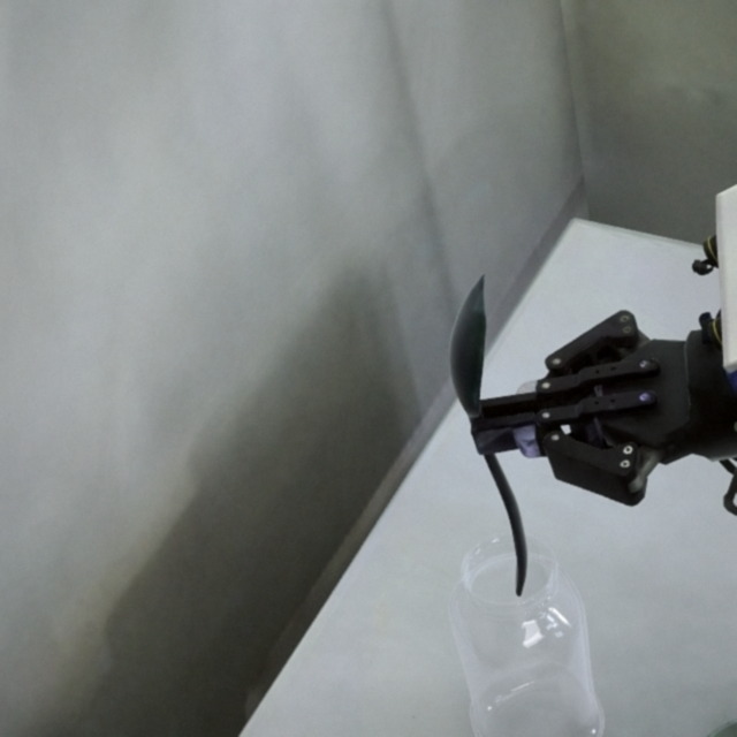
The estimated depth of the black spoon at <463, 352> from the camera is 1.23 m.
Measured from the camera, point <137, 397> is 1.75 m away.
From the lens, point <311, 251> is about 1.93 m away.
The camera sees point <636, 471> at a depth of 1.23 m.
The distance from the camera to point <506, 432> comes out to 1.28 m.
From where the picture was taken, point <454, 227> is about 2.17 m away.
